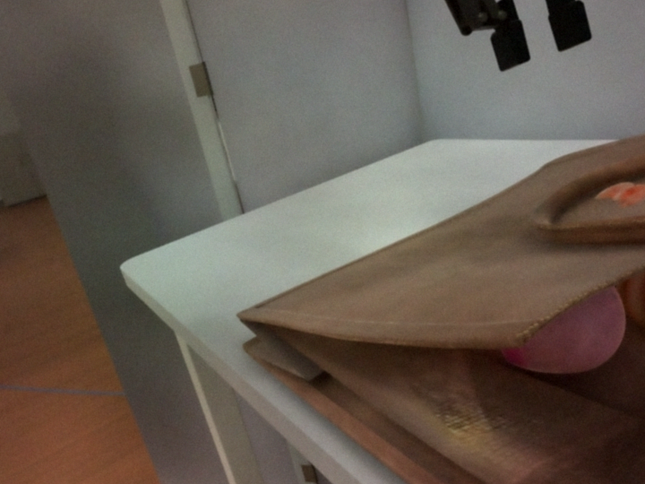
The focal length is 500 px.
measured depth of the surface at (268, 275) (centimeters) = 50
nearer to lens (the surface at (345, 409) / the surface at (341, 69)) = surface at (345, 409)
direct distance the surface at (326, 139)–the surface at (429, 168) (centimeters) = 18
the surface at (429, 168) depth value (centimeters) = 75
the surface at (374, 16) camera distance (centimeters) = 83
